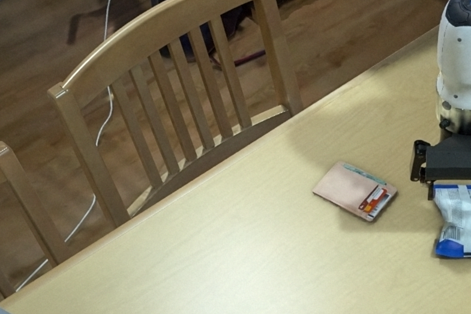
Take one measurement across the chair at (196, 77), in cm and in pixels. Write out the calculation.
Physical size ≈ 47.0 cm
Endpoints: (75, 155), (281, 24)
Apparent size = sqrt((281 - 75)^2 + (155 - 24)^2) = 244 px
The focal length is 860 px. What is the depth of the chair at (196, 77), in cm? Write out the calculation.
Depth = focal length * physical size / apparent size = 860 * 47.0 / 244 = 165.7 cm
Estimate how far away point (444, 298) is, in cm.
118.8
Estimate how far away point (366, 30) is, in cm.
278.6
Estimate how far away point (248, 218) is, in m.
1.314
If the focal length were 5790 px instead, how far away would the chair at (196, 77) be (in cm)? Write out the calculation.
Depth = focal length * physical size / apparent size = 5790 * 47.0 / 244 = 1115.3 cm
